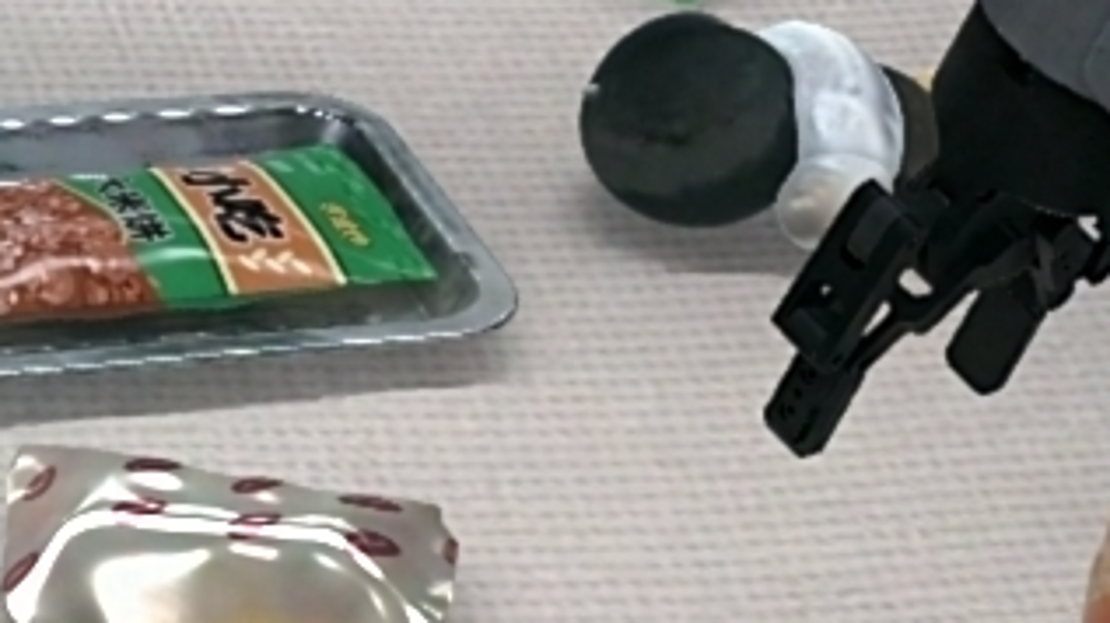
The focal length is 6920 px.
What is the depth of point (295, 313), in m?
2.54
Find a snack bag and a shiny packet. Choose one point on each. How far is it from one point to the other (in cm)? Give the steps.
Snack bag: pixel (267, 215), depth ≈ 254.2 cm
Shiny packet: pixel (148, 544), depth ≈ 231.7 cm
Offset across the image ≈ 11.7 cm
Depth offset = 254.2 - 231.7 = 22.5 cm
Distance = √(offset across the image² + depth offset²) = √(11.7² + 22.5²) = 25.4 cm
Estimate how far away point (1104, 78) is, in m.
2.07
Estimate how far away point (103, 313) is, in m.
2.50
